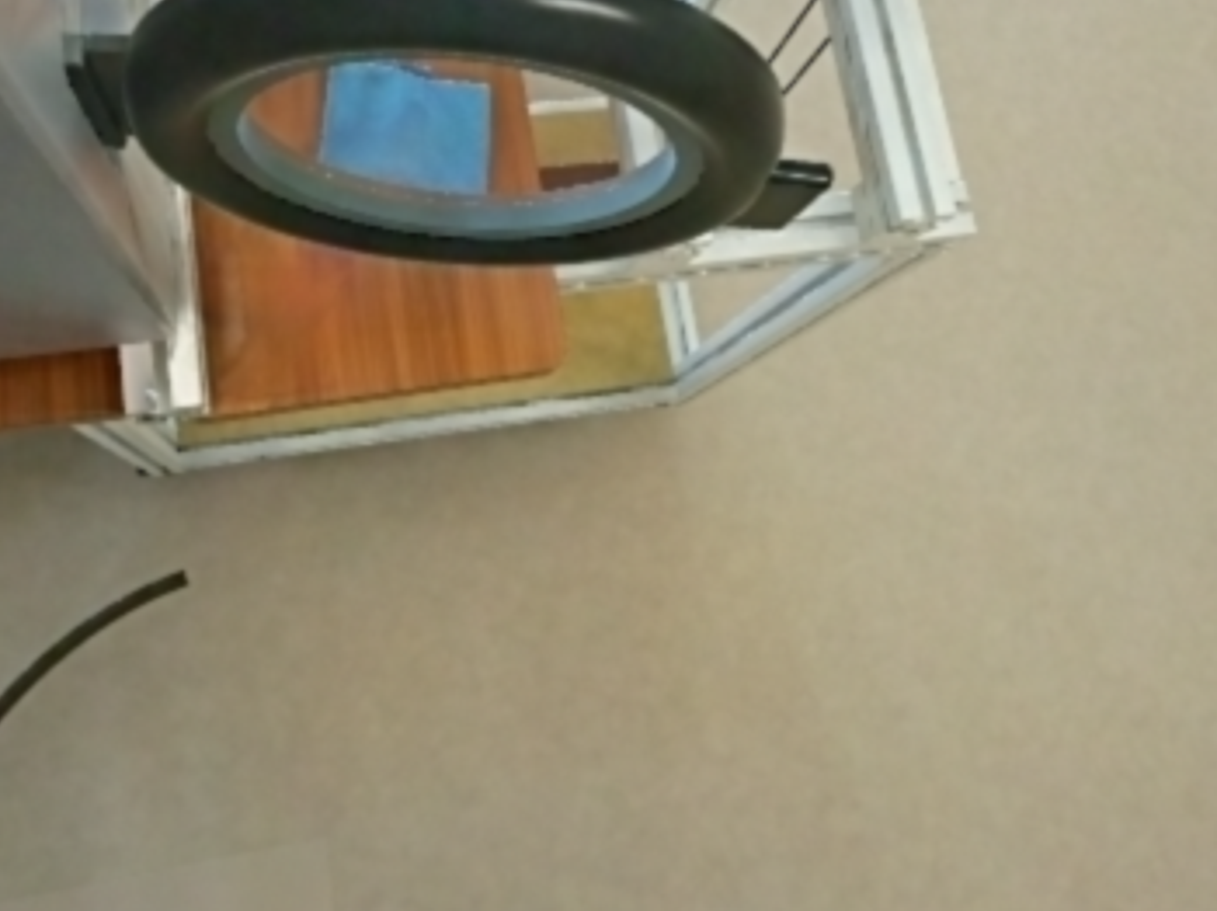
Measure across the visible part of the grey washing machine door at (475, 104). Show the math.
Physical span ≈ 23.0 cm
Opposite edges: (114, 104), (785, 104)
Span in pixels = 785 - 114 = 671 px
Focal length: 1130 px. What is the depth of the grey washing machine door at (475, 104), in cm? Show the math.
Depth = focal length × physical span / span in pixels = 1130 × 23.0 / 671 = 38.7 cm
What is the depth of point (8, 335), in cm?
52.4
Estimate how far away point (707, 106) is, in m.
0.36
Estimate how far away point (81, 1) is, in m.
0.56
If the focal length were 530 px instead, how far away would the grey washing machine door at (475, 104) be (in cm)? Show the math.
Depth = focal length × physical span / span in pixels = 530 × 23.0 / 671 = 18.2 cm
